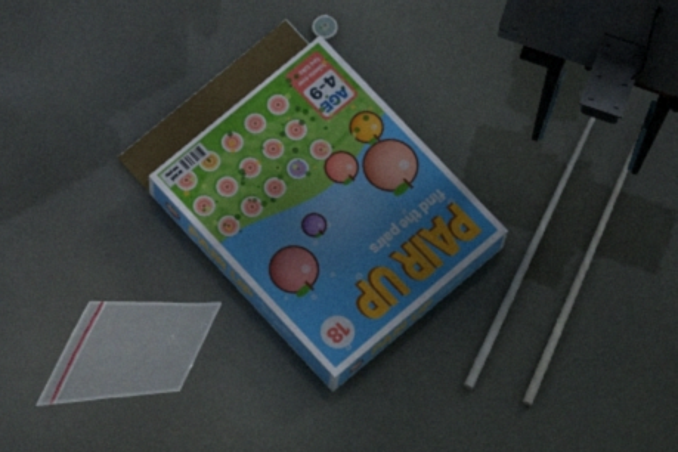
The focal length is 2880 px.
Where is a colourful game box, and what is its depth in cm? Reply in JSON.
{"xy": [333, 214], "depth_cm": 188.2}
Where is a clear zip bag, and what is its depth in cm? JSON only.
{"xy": [105, 365], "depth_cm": 188.6}
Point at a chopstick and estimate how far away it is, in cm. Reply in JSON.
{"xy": [579, 279], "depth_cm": 189.5}
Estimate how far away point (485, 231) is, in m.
1.875
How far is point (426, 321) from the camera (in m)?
1.896
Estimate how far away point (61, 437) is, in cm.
188.1
